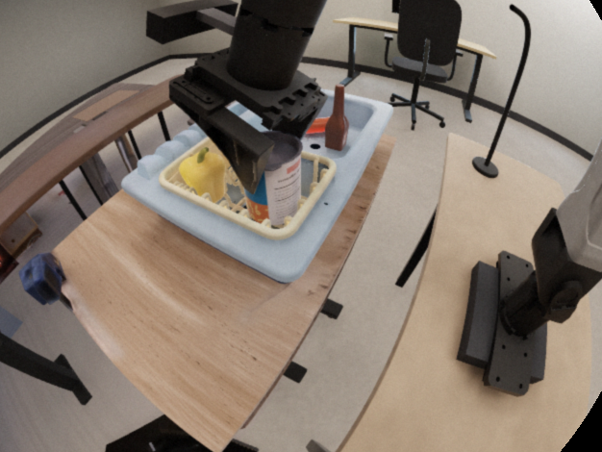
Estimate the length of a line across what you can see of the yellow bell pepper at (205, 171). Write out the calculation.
True size ≈ 5.7 cm
Opposite edges: (190, 156), (225, 191)
Size in the image = √((225 - 190)² + (191 - 156)²) = 49 px
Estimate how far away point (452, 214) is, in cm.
37.0
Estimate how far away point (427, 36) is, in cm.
135.9
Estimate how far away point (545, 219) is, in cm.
15.3
